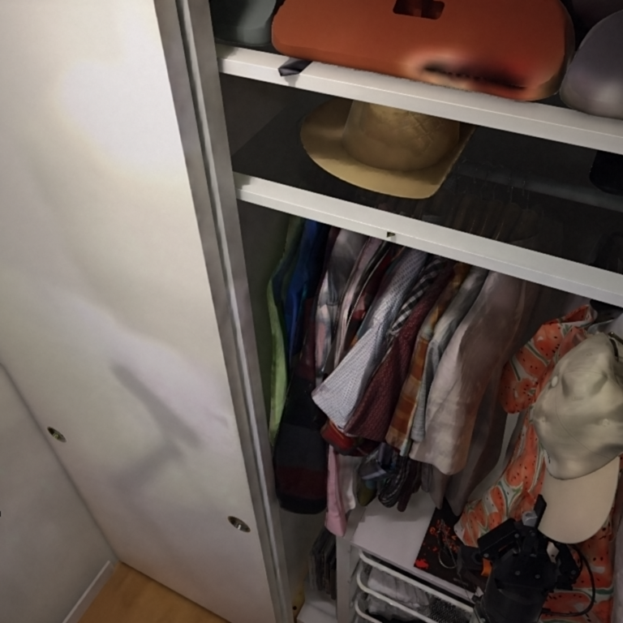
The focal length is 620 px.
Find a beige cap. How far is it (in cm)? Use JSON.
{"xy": [589, 451], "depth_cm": 69.4}
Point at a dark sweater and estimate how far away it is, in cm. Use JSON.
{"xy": [299, 461], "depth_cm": 137.4}
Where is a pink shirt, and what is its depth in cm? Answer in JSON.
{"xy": [341, 507], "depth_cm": 144.0}
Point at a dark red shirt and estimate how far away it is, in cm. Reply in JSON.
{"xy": [395, 362], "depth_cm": 106.4}
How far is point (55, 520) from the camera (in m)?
1.967
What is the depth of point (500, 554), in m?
0.805
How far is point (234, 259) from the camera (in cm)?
94.9
